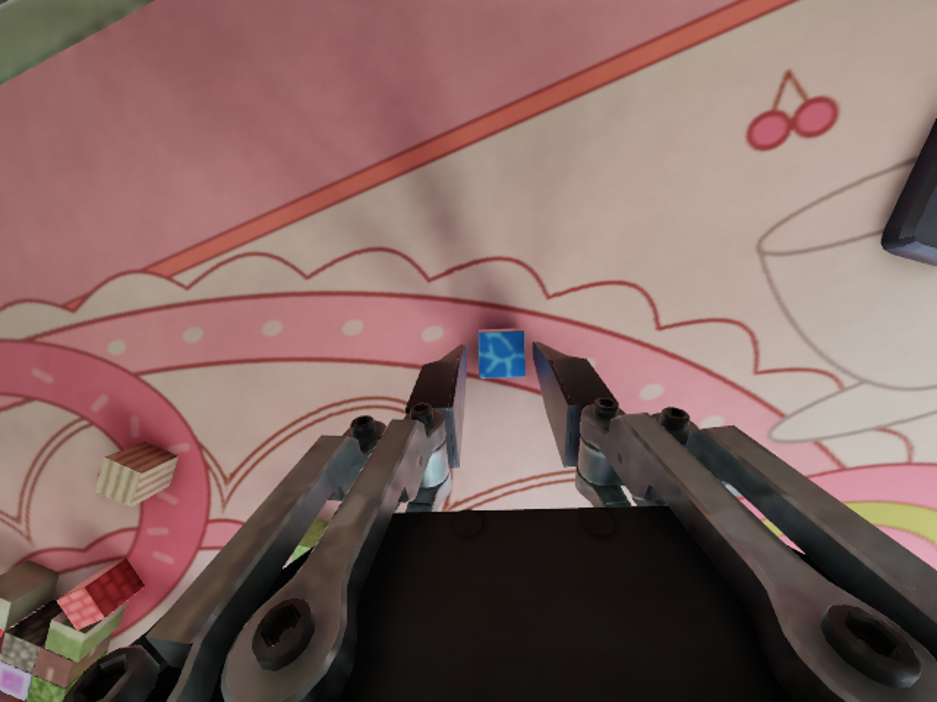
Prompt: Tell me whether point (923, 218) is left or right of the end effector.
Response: right

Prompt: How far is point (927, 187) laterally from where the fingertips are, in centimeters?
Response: 17cm to the right

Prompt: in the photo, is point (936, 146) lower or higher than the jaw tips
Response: higher

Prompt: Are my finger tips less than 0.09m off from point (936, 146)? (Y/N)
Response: N

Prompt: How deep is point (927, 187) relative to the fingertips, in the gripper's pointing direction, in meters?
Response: 0.02m

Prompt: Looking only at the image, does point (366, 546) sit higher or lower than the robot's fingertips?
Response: lower

